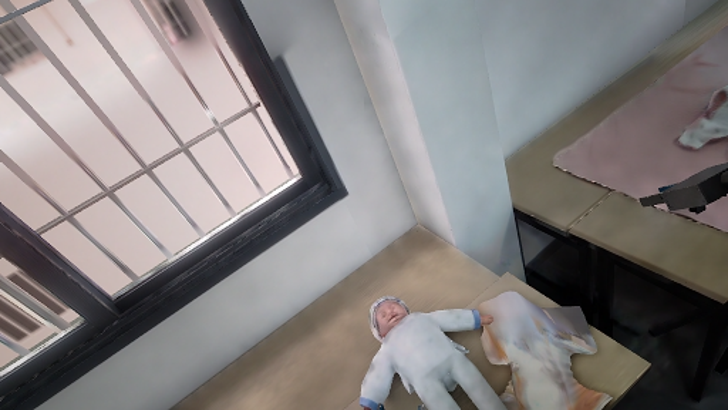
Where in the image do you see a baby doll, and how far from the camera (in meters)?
(423, 356), 0.976 meters

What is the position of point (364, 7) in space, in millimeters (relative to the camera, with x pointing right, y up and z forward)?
(2, 451, 924)

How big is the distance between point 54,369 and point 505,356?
3.848ft

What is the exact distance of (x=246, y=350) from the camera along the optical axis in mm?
1321

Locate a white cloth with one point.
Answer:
(546, 386)

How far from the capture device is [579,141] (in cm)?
152.0

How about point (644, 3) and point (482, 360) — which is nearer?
point (482, 360)

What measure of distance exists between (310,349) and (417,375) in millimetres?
407

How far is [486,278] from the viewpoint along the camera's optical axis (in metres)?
1.21

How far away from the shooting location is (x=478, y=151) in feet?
3.94

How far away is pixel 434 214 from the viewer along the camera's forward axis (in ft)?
4.31

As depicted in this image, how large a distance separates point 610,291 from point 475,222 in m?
0.61

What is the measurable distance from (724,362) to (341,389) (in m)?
1.36

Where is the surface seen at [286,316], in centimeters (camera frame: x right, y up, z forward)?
(-25.9, -37.3, 134.9)

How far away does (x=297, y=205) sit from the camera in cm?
124.8

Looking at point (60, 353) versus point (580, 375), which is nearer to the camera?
point (580, 375)

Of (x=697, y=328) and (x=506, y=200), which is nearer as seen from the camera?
(x=506, y=200)

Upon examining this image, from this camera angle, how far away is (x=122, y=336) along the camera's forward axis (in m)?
1.09

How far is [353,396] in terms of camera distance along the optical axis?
1077 millimetres
